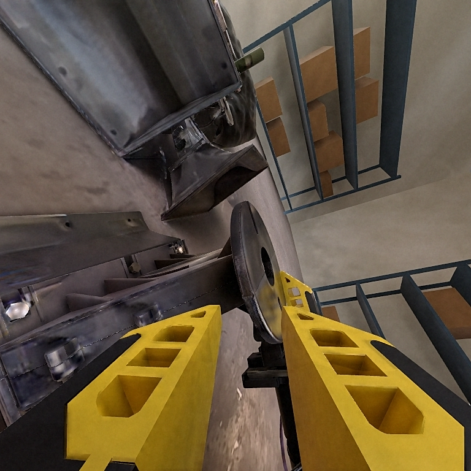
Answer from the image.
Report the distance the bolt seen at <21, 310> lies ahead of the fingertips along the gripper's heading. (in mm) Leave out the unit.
19
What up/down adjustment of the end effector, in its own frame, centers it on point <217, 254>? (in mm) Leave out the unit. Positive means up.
-11
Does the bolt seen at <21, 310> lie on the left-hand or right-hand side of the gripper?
left
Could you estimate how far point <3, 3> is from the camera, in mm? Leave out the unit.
220
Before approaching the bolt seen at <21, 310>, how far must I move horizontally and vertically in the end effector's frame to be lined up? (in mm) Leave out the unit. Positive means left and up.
147, -24
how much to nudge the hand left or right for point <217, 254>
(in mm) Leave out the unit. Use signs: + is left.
28
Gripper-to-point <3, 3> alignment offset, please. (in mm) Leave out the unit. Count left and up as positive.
285, 224
